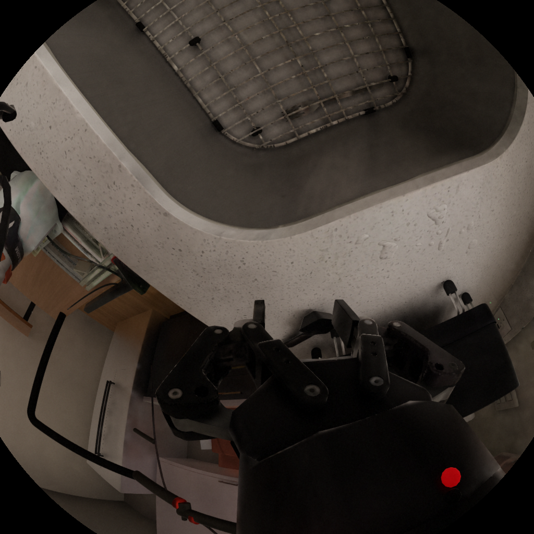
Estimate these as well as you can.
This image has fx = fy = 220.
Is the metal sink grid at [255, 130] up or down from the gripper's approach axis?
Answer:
up
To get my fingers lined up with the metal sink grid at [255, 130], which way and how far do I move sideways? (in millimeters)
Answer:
left: 35
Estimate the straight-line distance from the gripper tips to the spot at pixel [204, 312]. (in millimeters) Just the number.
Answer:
164
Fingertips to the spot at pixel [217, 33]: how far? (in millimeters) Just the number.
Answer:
409
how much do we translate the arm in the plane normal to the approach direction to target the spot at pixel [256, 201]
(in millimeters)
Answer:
left: 33 and up: 88
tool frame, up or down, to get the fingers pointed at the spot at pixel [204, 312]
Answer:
down
